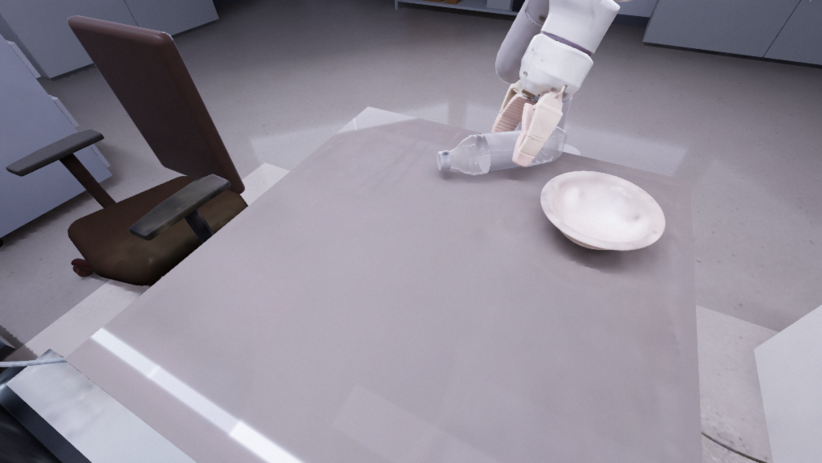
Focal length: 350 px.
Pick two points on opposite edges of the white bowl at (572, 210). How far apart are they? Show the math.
Real size ≈ 14.8 cm
Opposite edges: (542, 208), (662, 212)
Apparent size = sqrt((662 - 542)^2 + (212 - 208)^2) = 120 px
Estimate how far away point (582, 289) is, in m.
0.424
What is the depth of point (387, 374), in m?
0.361
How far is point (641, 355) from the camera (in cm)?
36.7
